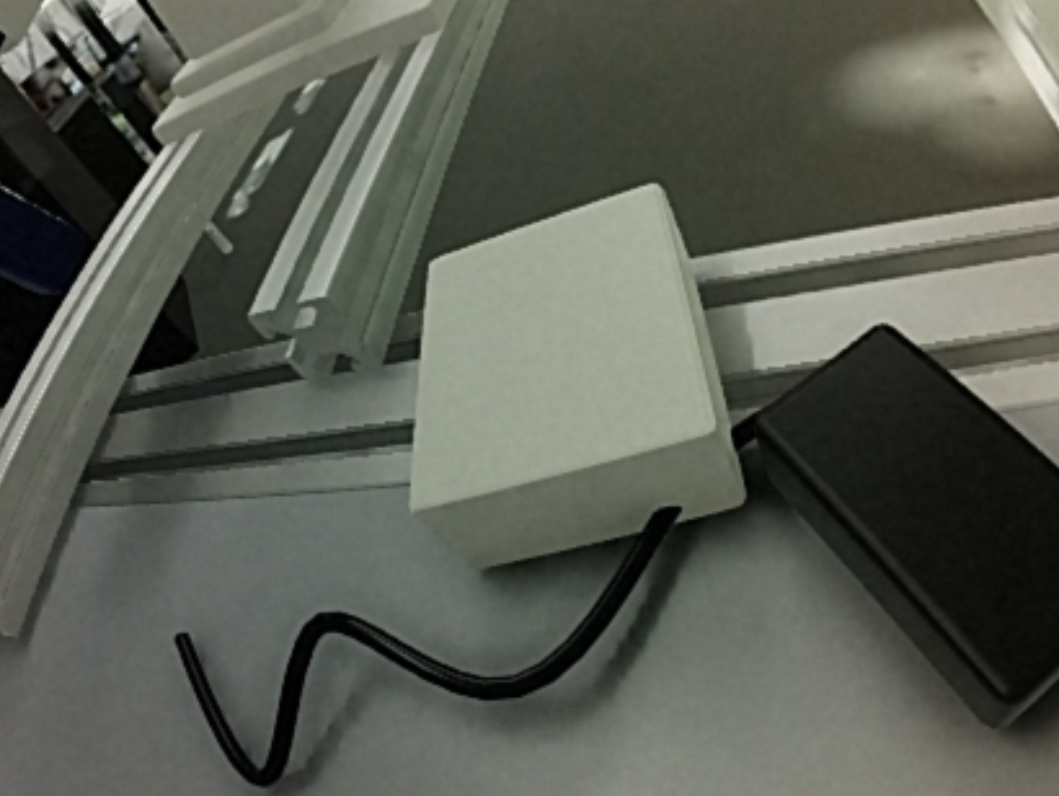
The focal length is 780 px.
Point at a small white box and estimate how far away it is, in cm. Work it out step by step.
Position in the image: (564, 342)
Endpoints: (416, 415), (710, 341)
Size in pixels = sqrt((710 - 416)**2 + (415 - 341)**2) = 303 px
Actual size ~ 6.0 cm
Distance = focal length * actual size / size in pixels = 780 * 6.0 / 303 = 15.4 cm
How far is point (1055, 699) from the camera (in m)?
0.10
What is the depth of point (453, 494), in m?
0.14
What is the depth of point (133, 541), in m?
0.21
